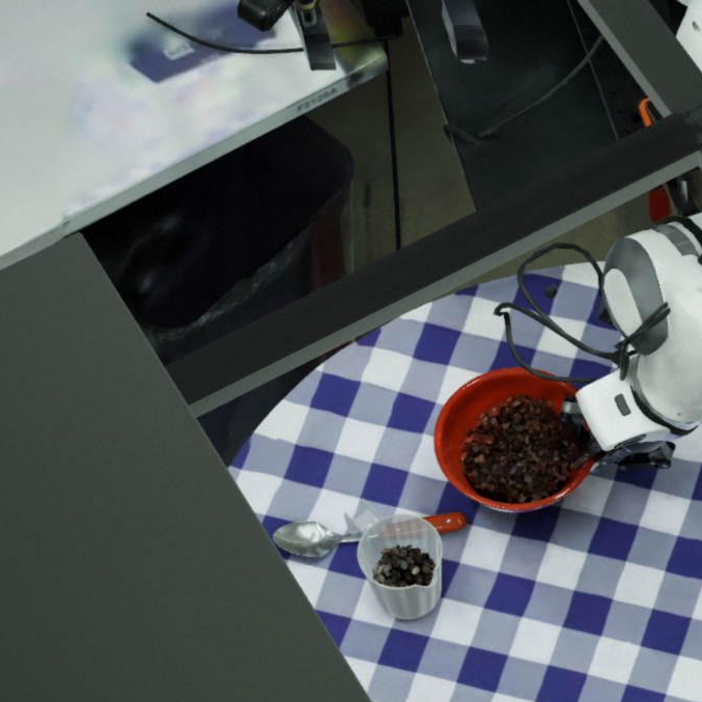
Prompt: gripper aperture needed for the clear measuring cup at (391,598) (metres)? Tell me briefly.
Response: Best guess: 0.08 metres.

